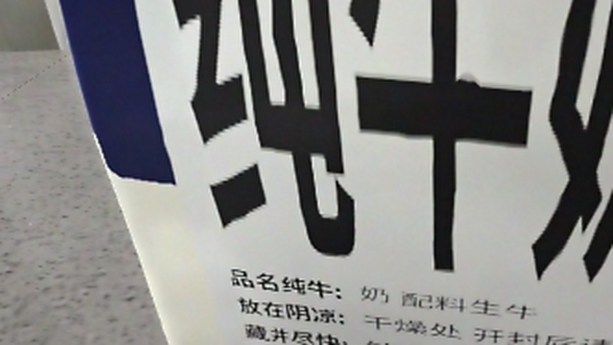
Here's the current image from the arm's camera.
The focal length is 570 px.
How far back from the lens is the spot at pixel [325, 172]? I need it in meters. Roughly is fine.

It's 0.05 meters away.

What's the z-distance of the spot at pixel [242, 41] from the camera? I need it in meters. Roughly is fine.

Maybe 0.05 meters.

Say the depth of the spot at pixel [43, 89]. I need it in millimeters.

The camera is 484 millimeters from the spot at pixel [43, 89].

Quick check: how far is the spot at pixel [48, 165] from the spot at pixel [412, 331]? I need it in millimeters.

Roughly 341 millimeters.

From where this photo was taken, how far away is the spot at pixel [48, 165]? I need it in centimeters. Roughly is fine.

The spot at pixel [48, 165] sits about 36 centimeters away.

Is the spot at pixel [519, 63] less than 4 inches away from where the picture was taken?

yes

